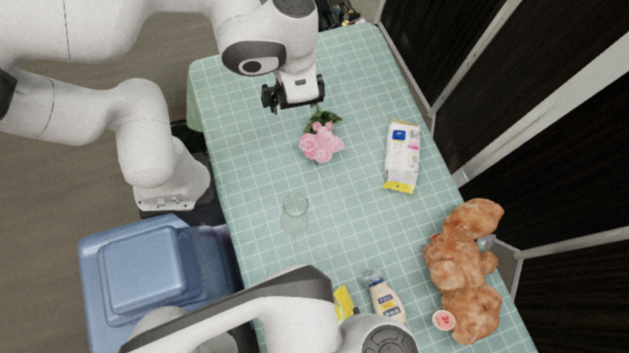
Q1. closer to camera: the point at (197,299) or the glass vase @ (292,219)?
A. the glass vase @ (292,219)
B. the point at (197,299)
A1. A. the glass vase @ (292,219)

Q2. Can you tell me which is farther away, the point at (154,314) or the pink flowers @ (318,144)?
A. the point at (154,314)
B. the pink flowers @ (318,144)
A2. B. the pink flowers @ (318,144)

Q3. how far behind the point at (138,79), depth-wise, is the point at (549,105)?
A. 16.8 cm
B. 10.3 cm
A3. A. 16.8 cm

